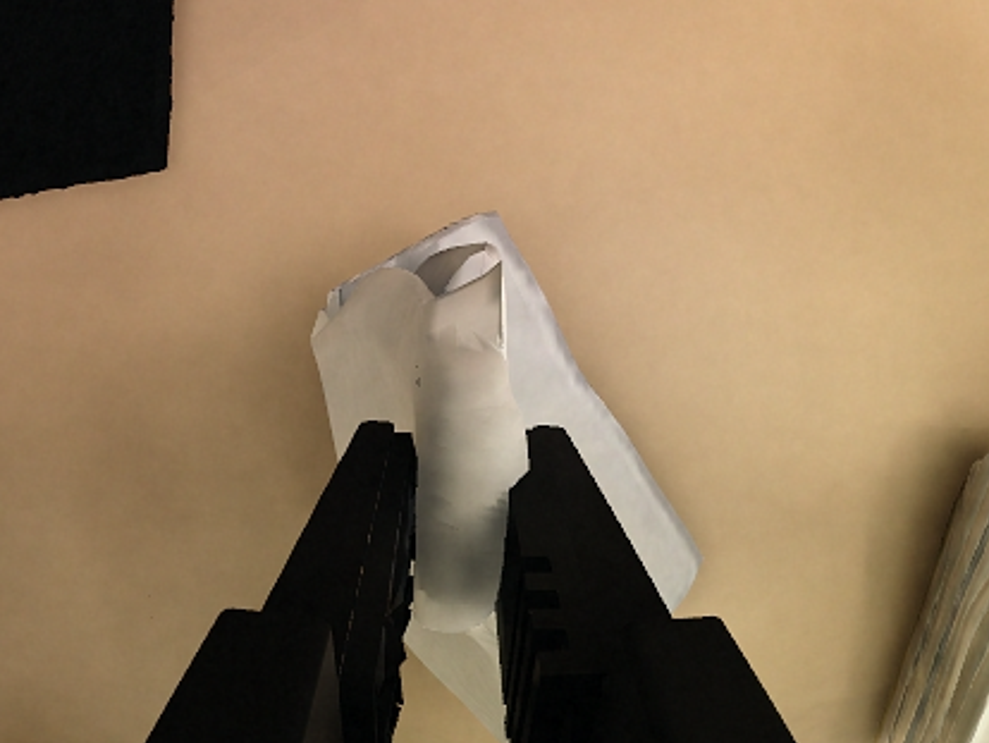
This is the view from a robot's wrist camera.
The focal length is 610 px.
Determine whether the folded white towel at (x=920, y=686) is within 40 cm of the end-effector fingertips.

Yes

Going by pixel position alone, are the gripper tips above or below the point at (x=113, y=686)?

Above

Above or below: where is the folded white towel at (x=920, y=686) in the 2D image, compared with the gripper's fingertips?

Below

